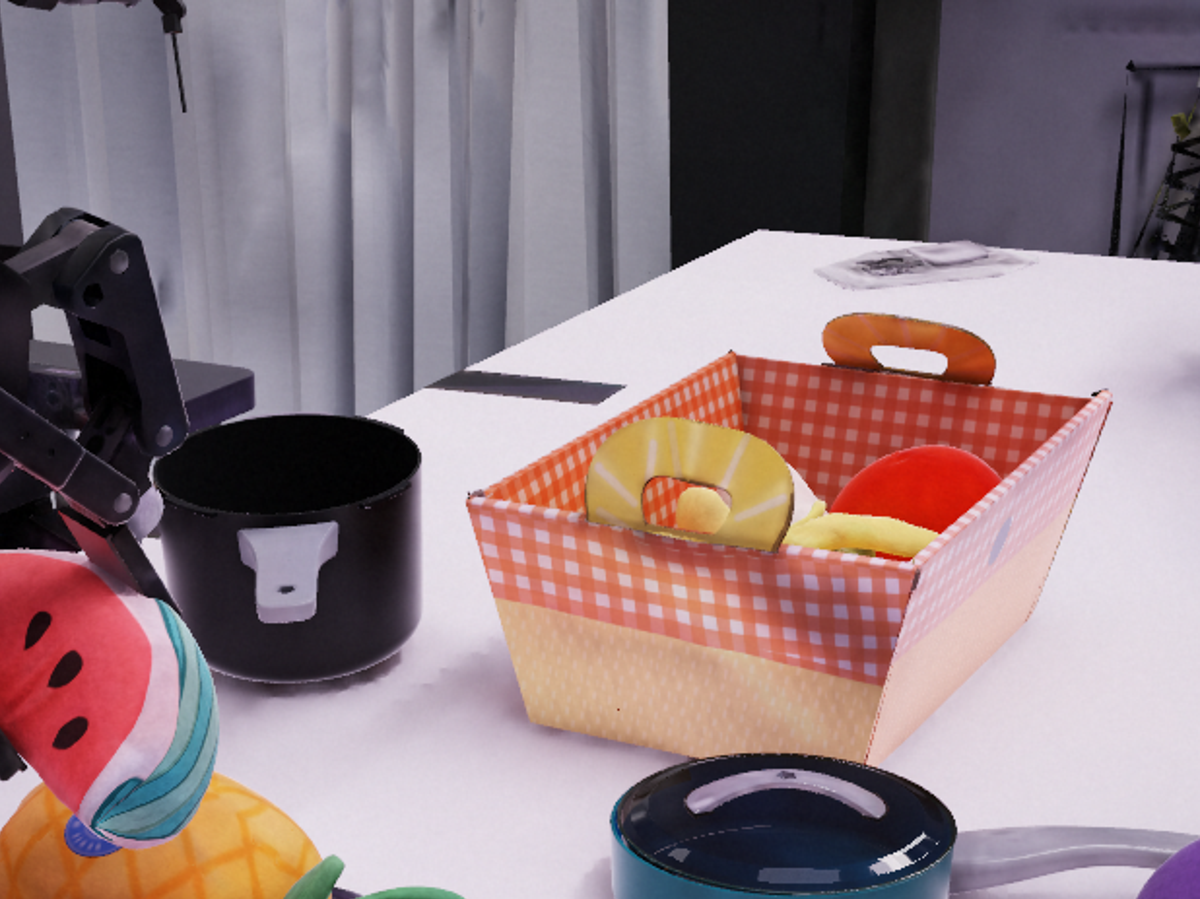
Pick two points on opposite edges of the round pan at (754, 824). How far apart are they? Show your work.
Physical size ≈ 11.1 cm
Opposite edges: (617, 824), (955, 824)
Apparent size = 955 − 617 = 338 px
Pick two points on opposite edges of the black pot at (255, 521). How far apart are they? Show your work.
Physical size ≈ 10.8 cm
Opposite edges: (163, 551), (422, 542)
Apparent size = √((422 − 163)² + (551 − 542)²) = 259 px
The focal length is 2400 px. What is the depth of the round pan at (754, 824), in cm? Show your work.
Distance from the camera = focal length × physical size / apparent size = 2400 × 11.1 / 338 = 78.8 cm
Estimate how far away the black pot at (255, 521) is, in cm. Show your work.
Distance from the camera = focal length × physical size / apparent size = 2400 × 10.8 / 259 = 100.1 cm
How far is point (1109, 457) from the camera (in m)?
1.30
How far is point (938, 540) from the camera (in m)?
0.85
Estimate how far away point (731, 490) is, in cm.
86.2
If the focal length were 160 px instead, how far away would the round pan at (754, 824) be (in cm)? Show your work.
Distance from the camera = focal length × physical size / apparent size = 160 × 11.1 / 338 = 5.3 cm
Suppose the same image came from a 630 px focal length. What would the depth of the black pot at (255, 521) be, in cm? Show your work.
Distance from the camera = focal length × physical size / apparent size = 630 × 10.8 / 259 = 26.3 cm
